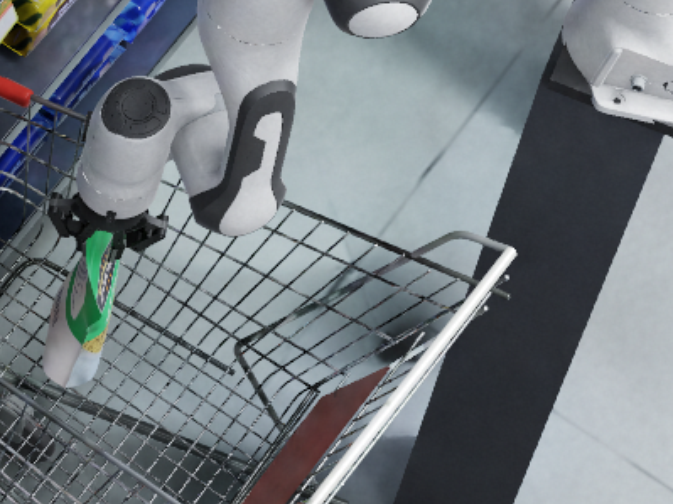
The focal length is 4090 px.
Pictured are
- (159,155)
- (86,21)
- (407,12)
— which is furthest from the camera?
(86,21)

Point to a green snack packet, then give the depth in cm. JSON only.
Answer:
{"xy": [81, 285], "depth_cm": 451.4}

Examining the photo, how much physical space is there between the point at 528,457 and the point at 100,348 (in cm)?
60.5

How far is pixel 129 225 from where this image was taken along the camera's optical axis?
4361mm

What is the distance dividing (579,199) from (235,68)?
52.2cm

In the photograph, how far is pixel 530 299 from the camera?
4.63 m

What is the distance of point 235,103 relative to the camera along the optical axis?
4089 mm

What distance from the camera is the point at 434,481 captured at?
5.08 metres

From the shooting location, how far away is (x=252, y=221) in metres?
4.23

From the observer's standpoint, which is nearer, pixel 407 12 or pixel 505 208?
pixel 407 12

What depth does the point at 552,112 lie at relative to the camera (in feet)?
14.08

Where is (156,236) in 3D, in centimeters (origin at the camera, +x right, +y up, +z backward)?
(-19.5, 1.6, -441.8)

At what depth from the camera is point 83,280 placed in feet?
14.80

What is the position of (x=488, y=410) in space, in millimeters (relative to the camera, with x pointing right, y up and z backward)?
(181, -189, -4879)

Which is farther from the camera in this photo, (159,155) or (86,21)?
(86,21)

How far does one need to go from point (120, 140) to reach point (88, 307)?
1.056ft

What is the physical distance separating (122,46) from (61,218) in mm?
998

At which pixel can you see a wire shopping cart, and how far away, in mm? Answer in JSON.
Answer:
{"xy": [306, 439], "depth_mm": 4561}

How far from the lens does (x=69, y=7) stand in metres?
4.97
